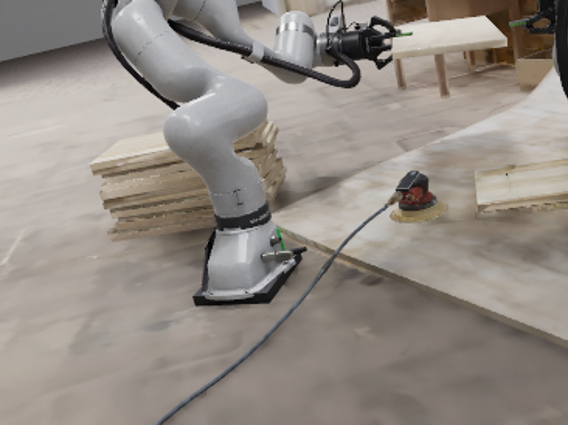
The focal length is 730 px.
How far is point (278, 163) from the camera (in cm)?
206.9
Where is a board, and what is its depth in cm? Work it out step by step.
Pixel: (471, 30)
Edge pixels: (392, 43), (499, 30)
Size in pixels = √((499 − 392)² + (43 − 30)²) = 108 px
Actual size ≈ 24.4 cm
Distance = focal length × actual size ÷ size in pixels = 730 × 24.4 ÷ 108 = 164.9 cm
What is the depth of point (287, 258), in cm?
147.4
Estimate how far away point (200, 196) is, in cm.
193.1
